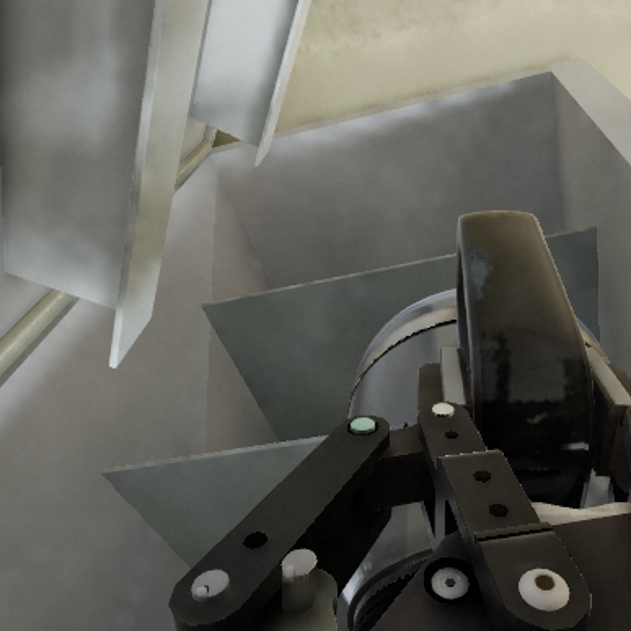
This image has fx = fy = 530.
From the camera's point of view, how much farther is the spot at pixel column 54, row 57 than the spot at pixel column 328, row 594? Looks like 7.7 inches.
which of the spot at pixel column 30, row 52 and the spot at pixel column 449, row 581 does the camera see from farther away Looks like the spot at pixel column 30, row 52.
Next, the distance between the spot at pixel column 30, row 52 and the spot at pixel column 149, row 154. About 3.2 inches, straight-line.
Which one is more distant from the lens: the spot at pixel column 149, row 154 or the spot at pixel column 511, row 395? I think the spot at pixel column 149, row 154.
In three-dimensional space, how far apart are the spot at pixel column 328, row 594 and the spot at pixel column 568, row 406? ~2.9 inches
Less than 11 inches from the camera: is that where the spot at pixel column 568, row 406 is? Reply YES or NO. YES.
